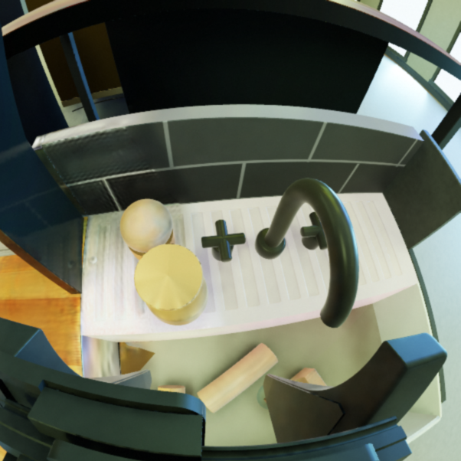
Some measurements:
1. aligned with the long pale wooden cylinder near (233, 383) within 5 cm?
no
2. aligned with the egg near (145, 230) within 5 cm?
no
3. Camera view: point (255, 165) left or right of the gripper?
right
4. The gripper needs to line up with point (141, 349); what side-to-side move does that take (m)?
left: 0.080 m
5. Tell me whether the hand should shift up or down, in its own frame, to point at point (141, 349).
down
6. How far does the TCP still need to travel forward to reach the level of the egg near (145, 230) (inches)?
2.2 in
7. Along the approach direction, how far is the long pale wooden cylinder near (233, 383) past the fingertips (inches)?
2.1 in
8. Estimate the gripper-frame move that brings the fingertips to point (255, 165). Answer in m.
right: 0.039 m, up: 0.126 m, forward: 0.100 m
